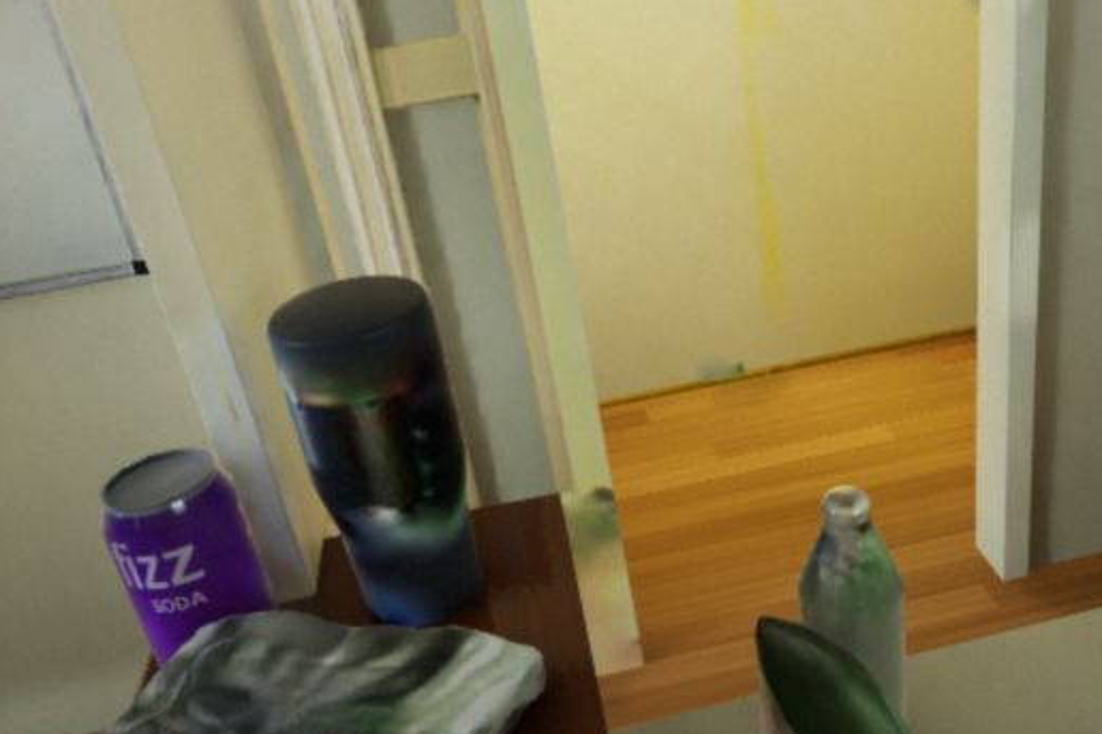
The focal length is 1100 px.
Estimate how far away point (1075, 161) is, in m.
1.88
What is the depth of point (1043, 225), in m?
1.92
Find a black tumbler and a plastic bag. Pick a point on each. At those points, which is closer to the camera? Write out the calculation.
Black tumbler: at (362, 328), depth ≈ 54.0 cm
Plastic bag: at (289, 700), depth ≈ 48.8 cm
Compare the depths: 48.8 < 54.0
Answer: plastic bag
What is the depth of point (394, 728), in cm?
49.2
